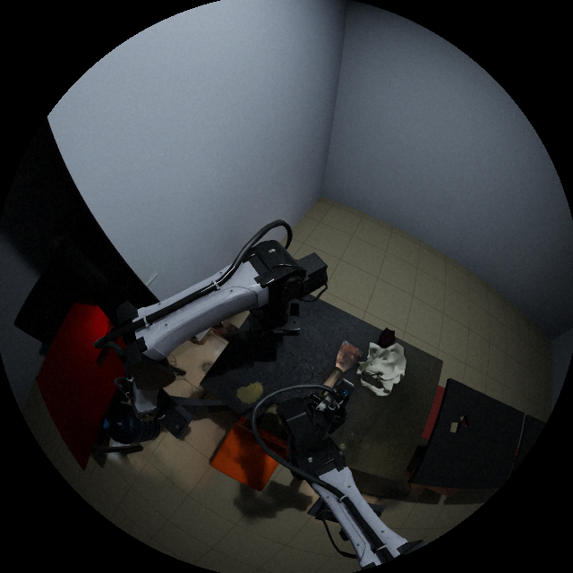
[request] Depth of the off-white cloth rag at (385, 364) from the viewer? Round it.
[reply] Seen from the camera, the off-white cloth rag at (385, 364) lies at a depth of 54 cm.
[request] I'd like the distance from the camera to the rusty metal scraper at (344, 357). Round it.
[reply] Looking through the camera, the rusty metal scraper at (344, 357) is about 57 cm away.
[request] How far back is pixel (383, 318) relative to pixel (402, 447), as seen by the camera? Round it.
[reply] Taking pixel (402, 447) as the reference, pixel (383, 318) is farther away by 116 cm.
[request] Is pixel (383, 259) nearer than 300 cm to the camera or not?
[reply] Yes
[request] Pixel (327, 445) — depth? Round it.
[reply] In this image, the depth of pixel (327, 445) is roughly 26 cm.
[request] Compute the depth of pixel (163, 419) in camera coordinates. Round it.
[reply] Judging by eye, pixel (163, 419) is 43 cm from the camera.
